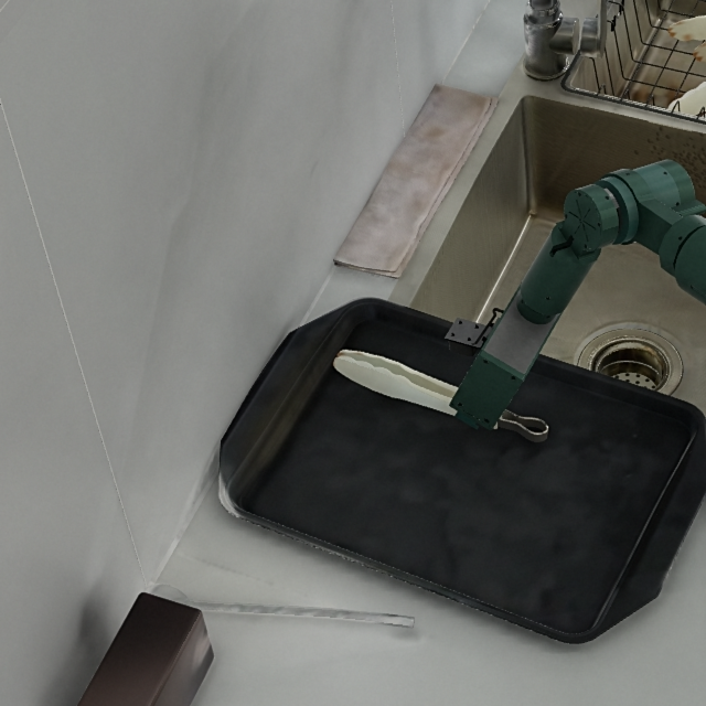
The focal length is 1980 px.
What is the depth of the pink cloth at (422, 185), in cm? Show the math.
Physical size ~ 7.2 cm
Edge pixels: (387, 165), (444, 198)
Apparent size = sqrt((444 - 387)**2 + (198 - 165)**2) = 66 px
Distance = focal length * physical size / apparent size = 1980 * 7.2 / 66 = 216.0 cm
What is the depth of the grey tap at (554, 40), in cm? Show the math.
Physical size ~ 5.8 cm
Edge pixels: (525, 40), (578, 40)
Apparent size = 578 - 525 = 53 px
Distance = focal length * physical size / apparent size = 1980 * 5.8 / 53 = 216.7 cm
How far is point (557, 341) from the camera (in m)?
2.145
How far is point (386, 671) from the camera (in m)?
1.689
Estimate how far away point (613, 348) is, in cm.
214.2
